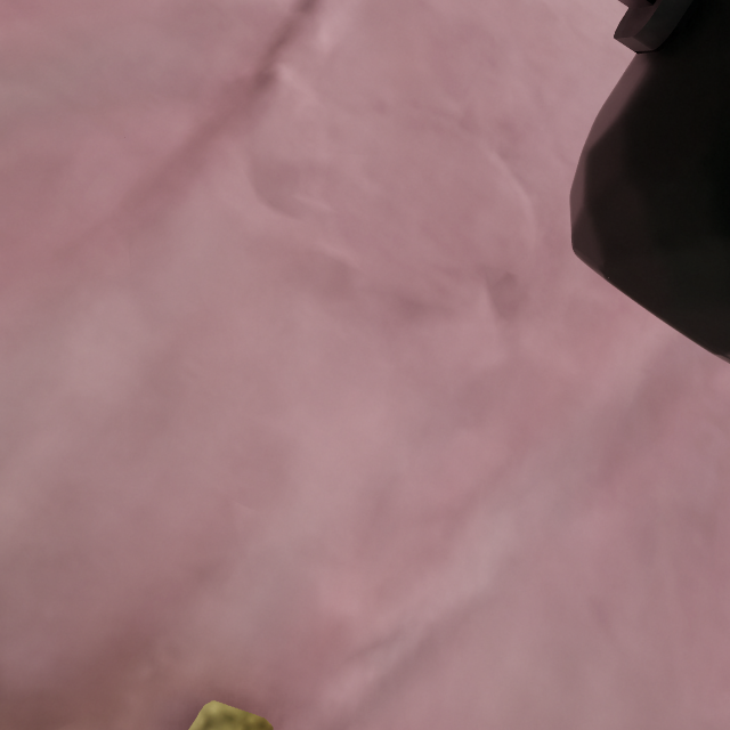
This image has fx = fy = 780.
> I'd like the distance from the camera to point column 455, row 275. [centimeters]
That's 28.3 centimeters.
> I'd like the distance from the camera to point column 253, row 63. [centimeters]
That's 28.5 centimeters.
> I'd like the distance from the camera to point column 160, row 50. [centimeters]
That's 26.8 centimeters.
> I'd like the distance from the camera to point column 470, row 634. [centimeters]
That's 23.2 centimeters.
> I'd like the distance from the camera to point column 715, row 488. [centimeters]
That's 29.6 centimeters.
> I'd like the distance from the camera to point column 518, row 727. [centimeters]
That's 22.7 centimeters.
